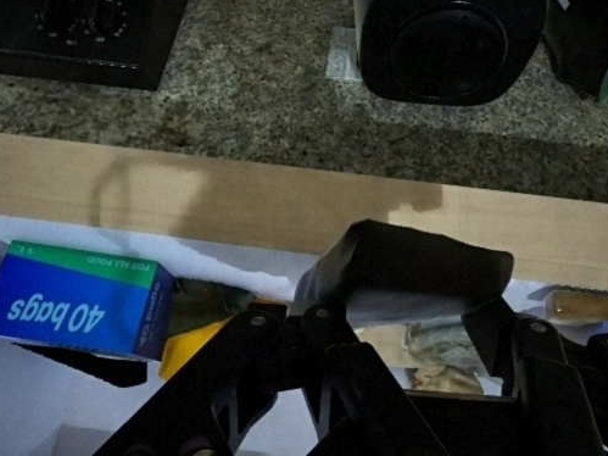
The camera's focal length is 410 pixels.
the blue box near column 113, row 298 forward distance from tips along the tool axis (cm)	15
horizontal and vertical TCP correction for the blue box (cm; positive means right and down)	[-22, +9]
